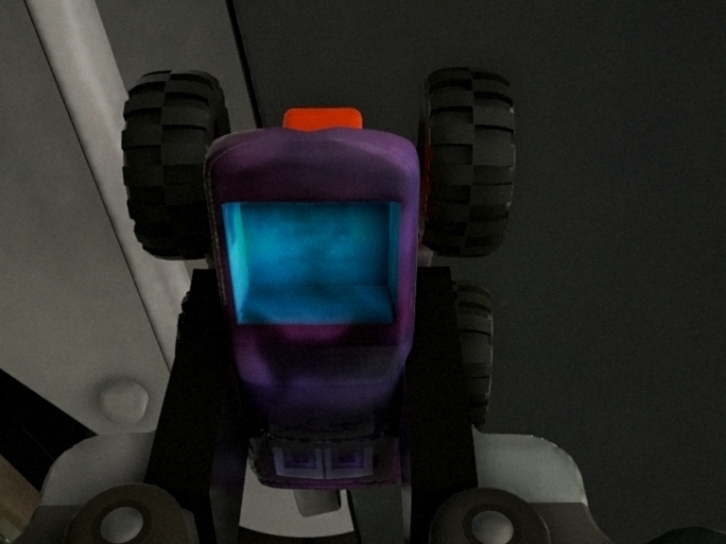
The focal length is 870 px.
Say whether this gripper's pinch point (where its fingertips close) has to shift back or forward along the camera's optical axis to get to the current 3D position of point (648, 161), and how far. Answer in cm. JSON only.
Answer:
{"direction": "forward", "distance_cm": 4.5}

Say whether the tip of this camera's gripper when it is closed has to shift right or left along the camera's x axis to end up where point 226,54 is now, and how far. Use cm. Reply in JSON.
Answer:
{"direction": "left", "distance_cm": 5.4}

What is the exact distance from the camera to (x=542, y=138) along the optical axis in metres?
0.171

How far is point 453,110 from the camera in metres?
0.115

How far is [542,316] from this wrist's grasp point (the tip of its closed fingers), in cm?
8.5

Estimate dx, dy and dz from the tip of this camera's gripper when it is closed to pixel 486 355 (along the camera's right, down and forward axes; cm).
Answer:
(2.5, 0.5, 1.0)

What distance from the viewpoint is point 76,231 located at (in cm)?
44.1

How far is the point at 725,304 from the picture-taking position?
0.649 feet

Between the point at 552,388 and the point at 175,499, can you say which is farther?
the point at 552,388

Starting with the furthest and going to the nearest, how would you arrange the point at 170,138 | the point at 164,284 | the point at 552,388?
the point at 552,388 → the point at 164,284 → the point at 170,138

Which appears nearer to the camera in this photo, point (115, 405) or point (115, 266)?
point (115, 266)

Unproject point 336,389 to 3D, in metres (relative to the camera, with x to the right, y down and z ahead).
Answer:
(-0.003, 0.014, 0.105)

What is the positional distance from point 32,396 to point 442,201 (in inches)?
24.76

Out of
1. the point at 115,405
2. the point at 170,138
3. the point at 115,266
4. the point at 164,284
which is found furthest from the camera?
the point at 115,405

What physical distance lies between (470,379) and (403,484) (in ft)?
0.094

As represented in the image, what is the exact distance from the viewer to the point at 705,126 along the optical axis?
0.169 metres

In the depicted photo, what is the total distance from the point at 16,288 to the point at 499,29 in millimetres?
375

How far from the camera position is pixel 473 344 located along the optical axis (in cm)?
14.0

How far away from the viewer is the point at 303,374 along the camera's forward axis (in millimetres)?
105

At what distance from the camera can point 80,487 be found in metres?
0.096

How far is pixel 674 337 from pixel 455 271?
56mm

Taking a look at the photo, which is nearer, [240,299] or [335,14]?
[240,299]

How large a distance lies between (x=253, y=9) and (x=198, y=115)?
48mm

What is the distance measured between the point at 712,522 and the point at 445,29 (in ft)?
0.561

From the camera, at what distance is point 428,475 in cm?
9.4

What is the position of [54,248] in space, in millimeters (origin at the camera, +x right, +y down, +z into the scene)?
(-158, -12, 448)

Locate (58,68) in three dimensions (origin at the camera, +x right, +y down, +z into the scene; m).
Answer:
(-0.054, -0.036, 0.155)
